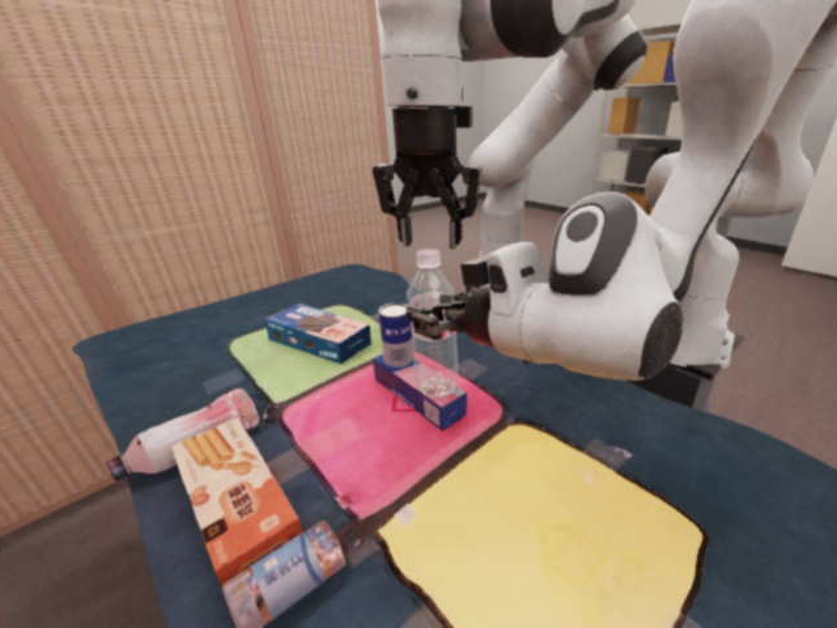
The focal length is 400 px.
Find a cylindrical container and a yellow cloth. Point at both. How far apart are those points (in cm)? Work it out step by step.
Cylindrical container: at (271, 595), depth ≈ 38.2 cm
Yellow cloth: at (602, 531), depth ≈ 48.2 cm
Gap in the image plane ≈ 34.9 cm
Depth gap = 48.2 - 38.2 = 10.0 cm
Straight-line distance = sqrt(gap in the image plane^2 + depth gap^2) = sqrt(34.9^2 + 10.0^2) = 36.3 cm
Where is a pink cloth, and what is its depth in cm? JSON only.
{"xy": [368, 444], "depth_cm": 60.9}
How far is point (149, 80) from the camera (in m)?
1.05
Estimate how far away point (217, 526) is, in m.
0.43
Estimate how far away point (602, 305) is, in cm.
35.5
